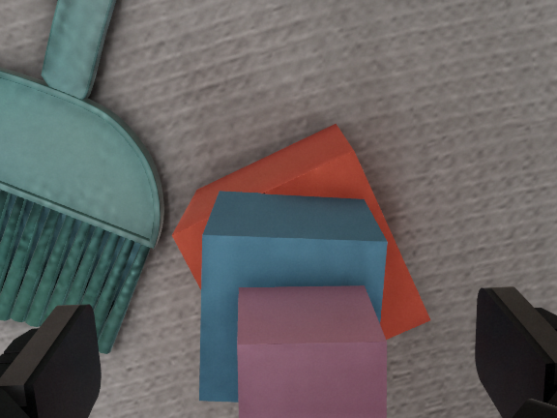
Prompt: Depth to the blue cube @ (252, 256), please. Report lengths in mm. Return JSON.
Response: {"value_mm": 180}

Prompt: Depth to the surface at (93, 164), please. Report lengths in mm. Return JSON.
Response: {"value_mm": 286}

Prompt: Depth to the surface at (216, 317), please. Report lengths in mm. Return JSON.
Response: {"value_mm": 184}

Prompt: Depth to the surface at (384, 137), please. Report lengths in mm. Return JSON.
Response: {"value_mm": 291}

